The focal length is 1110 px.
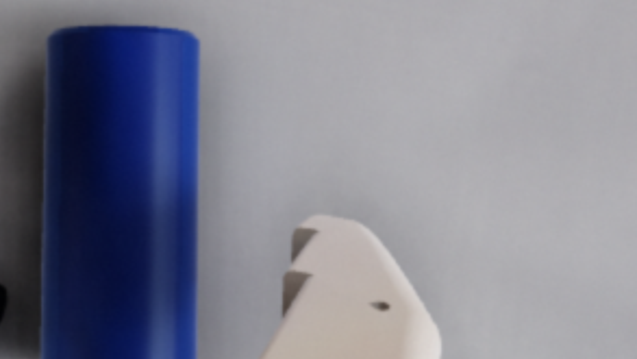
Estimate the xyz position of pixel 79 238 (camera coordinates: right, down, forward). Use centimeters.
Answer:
(-2.4, 0.6, 11.0)

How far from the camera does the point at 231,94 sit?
4.99 inches

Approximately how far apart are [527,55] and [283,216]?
1.32 inches

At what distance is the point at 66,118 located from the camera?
110 mm

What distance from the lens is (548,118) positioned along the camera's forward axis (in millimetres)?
131

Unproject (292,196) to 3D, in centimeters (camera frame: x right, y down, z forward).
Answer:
(-0.3, 0.2, 12.8)

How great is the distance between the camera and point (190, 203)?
114 millimetres

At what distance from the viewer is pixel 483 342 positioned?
0.131 meters

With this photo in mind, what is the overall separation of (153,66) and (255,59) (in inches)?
0.77

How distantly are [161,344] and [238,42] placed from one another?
0.036m

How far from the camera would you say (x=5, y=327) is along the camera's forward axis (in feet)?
0.407

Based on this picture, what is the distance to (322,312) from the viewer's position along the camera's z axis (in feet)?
0.294

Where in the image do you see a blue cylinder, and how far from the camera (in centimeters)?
(140,88), 10.9 centimeters

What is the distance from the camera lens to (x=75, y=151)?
0.360 ft

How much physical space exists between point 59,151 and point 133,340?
0.020 m
